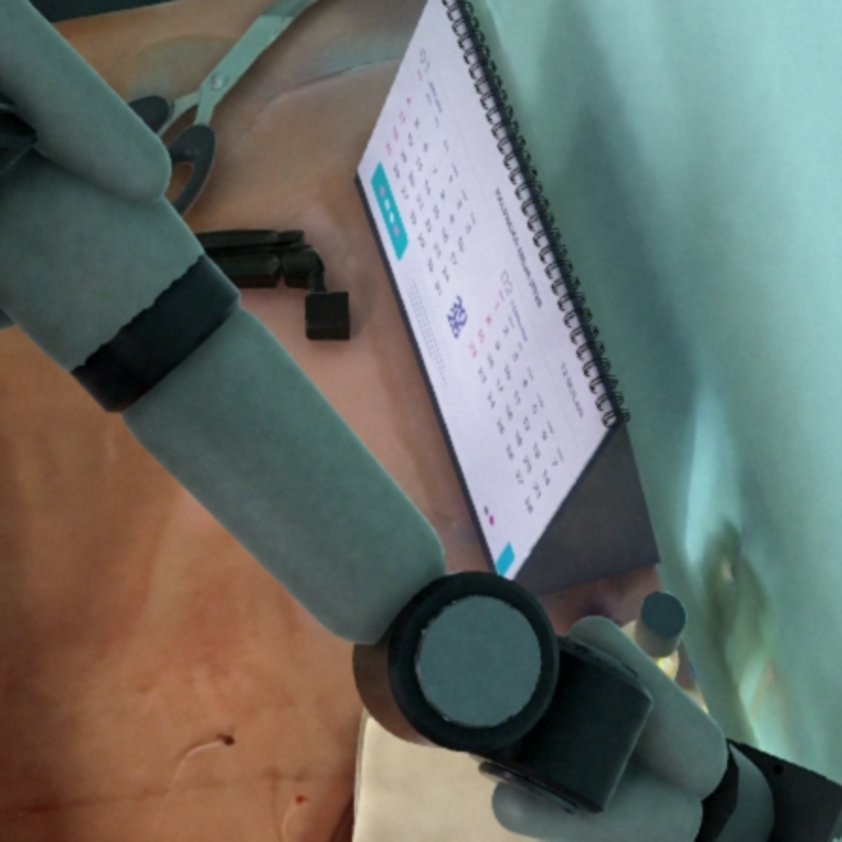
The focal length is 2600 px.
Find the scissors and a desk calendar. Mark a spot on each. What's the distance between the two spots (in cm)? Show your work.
Scissors: at (260, 31), depth ≈ 141.2 cm
Desk calendar: at (532, 528), depth ≈ 121.4 cm
Difference across the image ≈ 28.9 cm
Depth difference = 141.2 - 121.4 = 19.8 cm
Distance = √(difference across the image² + depth difference²) = √(28.9² + 19.8²) = 35.0 cm
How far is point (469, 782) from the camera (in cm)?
121.1
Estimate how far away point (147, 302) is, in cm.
89.9
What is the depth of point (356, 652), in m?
0.96
